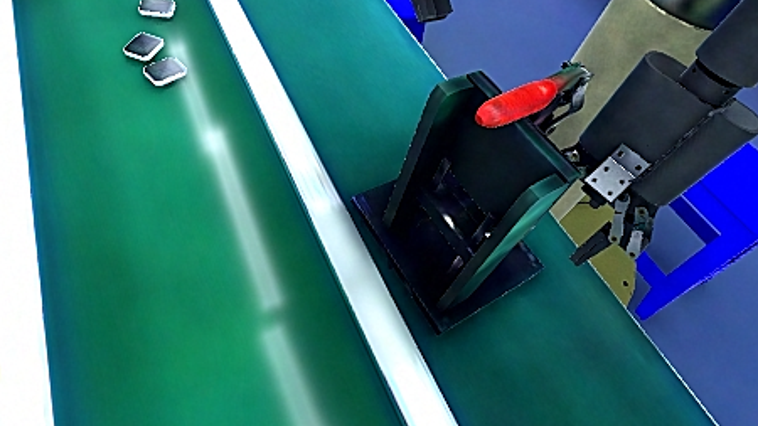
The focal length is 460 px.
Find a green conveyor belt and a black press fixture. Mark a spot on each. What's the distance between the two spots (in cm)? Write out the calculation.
Green conveyor belt: at (260, 364), depth ~ 42.1 cm
Black press fixture: at (479, 159), depth ~ 38.7 cm
Difference across the image ~ 27.2 cm
Depth difference = 42.1 - 38.7 = 3.4 cm
Distance = sqrt(difference across the image**2 + depth difference**2) = sqrt(27.2**2 + 3.4**2) = 27.4 cm
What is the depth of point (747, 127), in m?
0.33
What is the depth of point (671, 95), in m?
0.35
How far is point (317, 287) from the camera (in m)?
0.48
